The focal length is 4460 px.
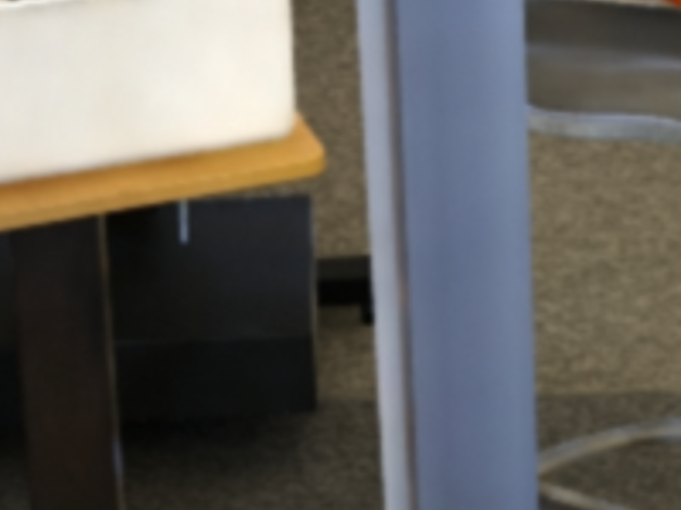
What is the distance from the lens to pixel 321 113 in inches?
217.06

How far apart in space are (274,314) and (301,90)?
1050 millimetres

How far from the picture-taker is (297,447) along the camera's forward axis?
4.638m

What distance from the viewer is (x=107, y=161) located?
138.64 inches

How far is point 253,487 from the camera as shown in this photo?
14.938 feet

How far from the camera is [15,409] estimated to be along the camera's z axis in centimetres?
456.3

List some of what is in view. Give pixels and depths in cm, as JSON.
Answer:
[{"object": "white basket", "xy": [35, 69], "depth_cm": 347.2}]

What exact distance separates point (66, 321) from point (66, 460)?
0.456 feet

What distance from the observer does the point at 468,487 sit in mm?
2986

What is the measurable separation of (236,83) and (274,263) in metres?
1.185

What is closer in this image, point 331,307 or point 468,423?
point 468,423

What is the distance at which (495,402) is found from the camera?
2.961 m

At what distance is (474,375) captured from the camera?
2.953m

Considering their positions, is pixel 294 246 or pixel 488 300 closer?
pixel 488 300

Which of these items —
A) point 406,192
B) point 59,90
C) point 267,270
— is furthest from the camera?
point 267,270

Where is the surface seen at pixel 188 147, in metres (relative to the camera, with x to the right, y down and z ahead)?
(-0.120, -0.085, 3.535)

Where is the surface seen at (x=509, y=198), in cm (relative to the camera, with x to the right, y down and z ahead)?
(11.0, -3.7, 290.3)
